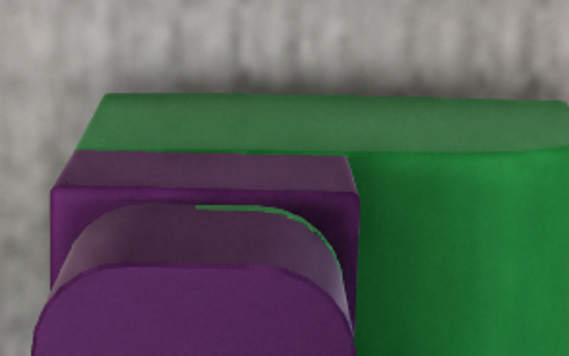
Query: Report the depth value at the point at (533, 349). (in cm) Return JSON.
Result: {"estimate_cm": 16.9}
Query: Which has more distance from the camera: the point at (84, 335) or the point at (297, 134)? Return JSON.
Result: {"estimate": "point at (297, 134)"}
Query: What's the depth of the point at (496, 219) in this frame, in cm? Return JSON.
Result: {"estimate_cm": 16.3}
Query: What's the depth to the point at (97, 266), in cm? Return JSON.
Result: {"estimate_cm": 12.2}
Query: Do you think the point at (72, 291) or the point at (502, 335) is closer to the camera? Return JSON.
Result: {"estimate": "point at (72, 291)"}
